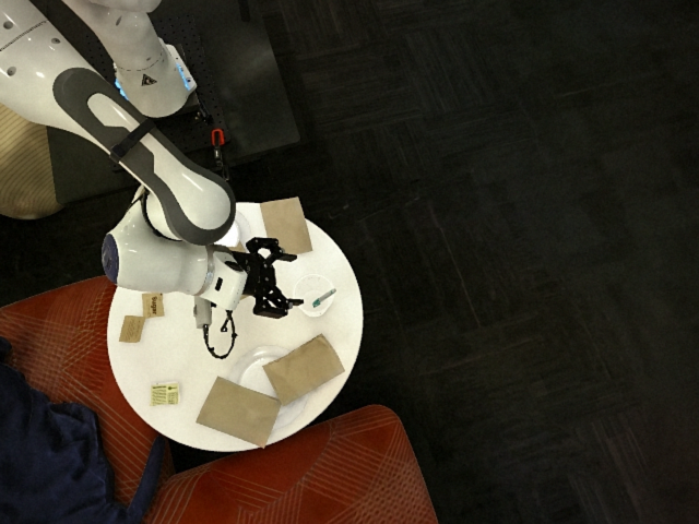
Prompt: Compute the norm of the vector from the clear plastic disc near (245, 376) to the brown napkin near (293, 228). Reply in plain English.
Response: It comes to 38 centimeters.

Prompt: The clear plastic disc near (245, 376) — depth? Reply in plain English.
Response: 100 centimeters, roughly.

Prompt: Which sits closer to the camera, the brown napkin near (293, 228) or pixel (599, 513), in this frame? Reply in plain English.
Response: Looks like the brown napkin near (293, 228).

